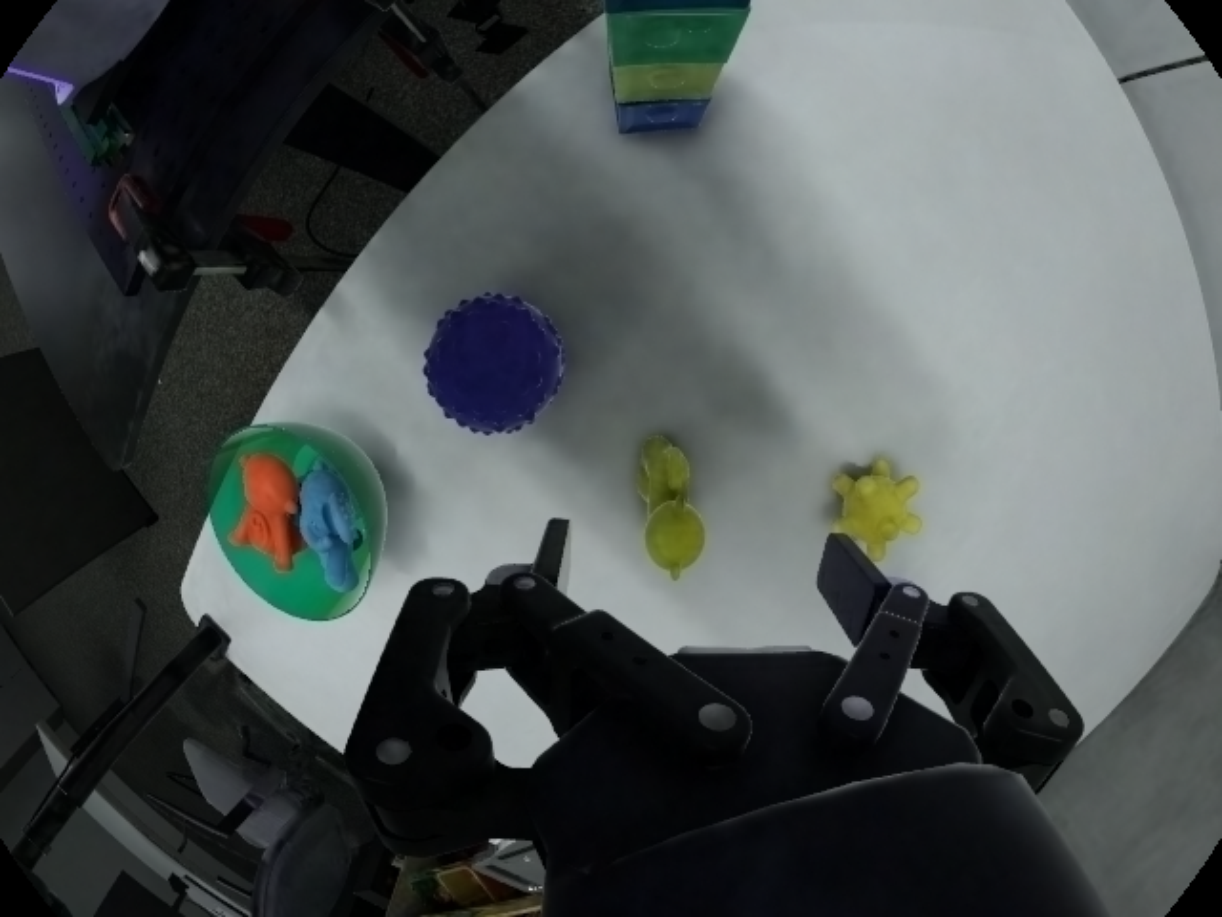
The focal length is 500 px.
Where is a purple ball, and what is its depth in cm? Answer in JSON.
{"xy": [514, 362], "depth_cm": 25.4}
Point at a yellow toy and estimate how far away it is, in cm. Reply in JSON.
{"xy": [659, 486], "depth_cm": 32.2}
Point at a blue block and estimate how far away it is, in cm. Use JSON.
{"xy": [661, 117], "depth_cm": 25.4}
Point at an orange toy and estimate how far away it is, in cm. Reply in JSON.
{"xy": [272, 533], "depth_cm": 30.2}
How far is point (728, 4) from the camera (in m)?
0.123
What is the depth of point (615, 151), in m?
0.286
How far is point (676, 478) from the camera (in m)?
0.308
